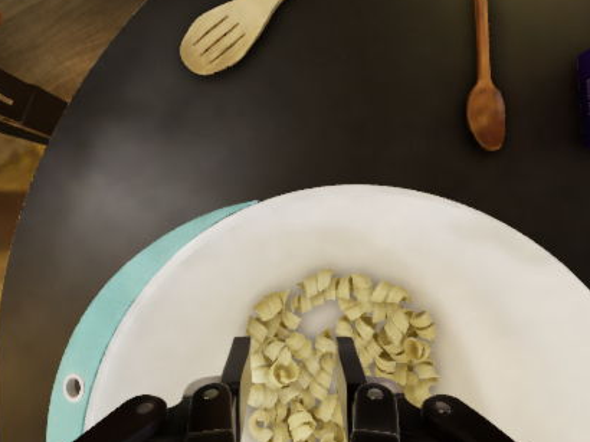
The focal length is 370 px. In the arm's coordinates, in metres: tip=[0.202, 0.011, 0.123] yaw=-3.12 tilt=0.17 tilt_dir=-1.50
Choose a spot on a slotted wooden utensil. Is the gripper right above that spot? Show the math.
Slotted wooden utensil: at (251, 20)
Where the gripper would land: (294, 286)
Gap right in the picture ≈ -0.042 m
Gap up in the picture ≈ 0.260 m
Picture right, in the arm's axes = (cos(yaw), sin(yaw)) = (cos(-3.12), sin(-3.12)) = (-1.000, -0.022)
Picture up, in the arm's axes = (-sin(yaw), cos(yaw)) = (0.022, -1.000)
Move = gap right * picture right + gap up * picture up = -0.042 * (-1.000, -0.022) + 0.260 * (0.022, -1.000) = (0.048, -0.259) m
Goal = tip + move = (0.202, 0.011) + (0.048, -0.259) = (0.250, -0.248) m
Length of the move = sqrt(0.048^2 + (-0.259)^2) = 0.263 m
Lined up (within 0.02 m)? 0.263 >= 0.02, so no
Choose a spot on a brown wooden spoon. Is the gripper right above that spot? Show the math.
Brown wooden spoon: at (487, 102)
Where the gripper would land: (294, 286)
Gap right in the picture ≈ 0.191 m
Gap up in the picture ≈ 0.176 m
Picture right, in the arm's axes = (cos(yaw), sin(yaw)) = (cos(-3.12), sin(-3.12)) = (-1.000, -0.022)
Picture up, in the arm's axes = (-sin(yaw), cos(yaw)) = (0.022, -1.000)
Move = gap right * picture right + gap up * picture up = 0.191 * (-1.000, -0.022) + 0.176 * (0.022, -1.000) = (-0.187, -0.180) m
Goal = tip + move = (0.202, 0.011) + (-0.187, -0.180) = (0.015, -0.169) m
Length of the move = sqrt((-0.187)^2 + (-0.180)^2) = 0.260 m
Lined up (within 0.02 m)? 0.260 >= 0.02, so no
